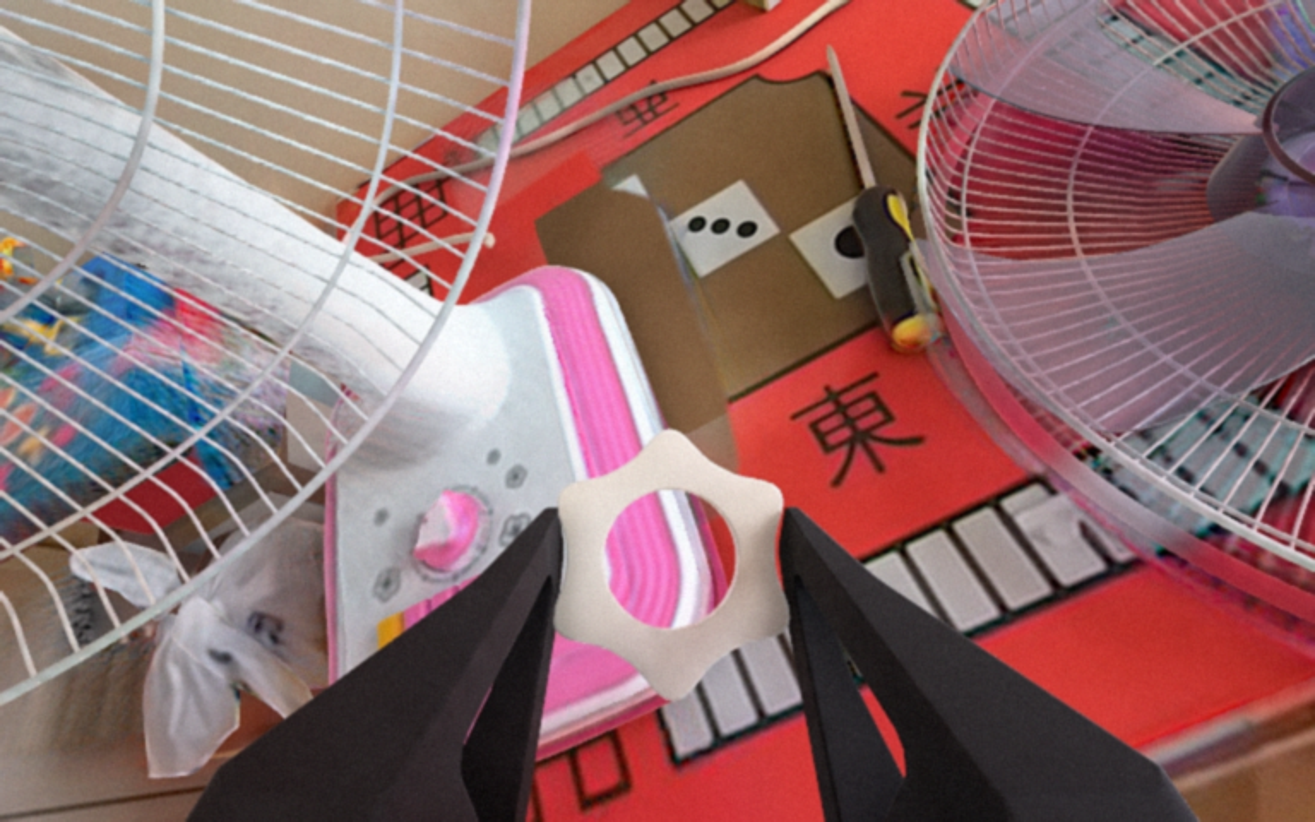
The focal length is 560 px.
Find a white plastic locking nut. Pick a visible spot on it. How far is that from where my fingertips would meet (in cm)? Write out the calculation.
Where the fingertips would meet: at (671, 527), depth ≈ 12.9 cm
White plastic locking nut: at (668, 663), depth ≈ 11.7 cm
Forward = object depth − fingertip depth = 11.7 − 12.9 = -1.2 cm
Right of the fingertips ≈ -0.1 cm
Down from the fingertips ≈ 2.6 cm
Total distance = √(forward² + right² + down²) = √((-1.2)² + (-0.1)² + 2.6²) = 2.9 cm
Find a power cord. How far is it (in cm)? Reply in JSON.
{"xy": [742, 67], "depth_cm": 45.1}
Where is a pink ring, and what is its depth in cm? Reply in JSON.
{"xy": [1172, 542], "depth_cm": 22.3}
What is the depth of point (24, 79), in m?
0.165
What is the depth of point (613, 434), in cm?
30.4
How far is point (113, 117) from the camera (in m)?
0.186
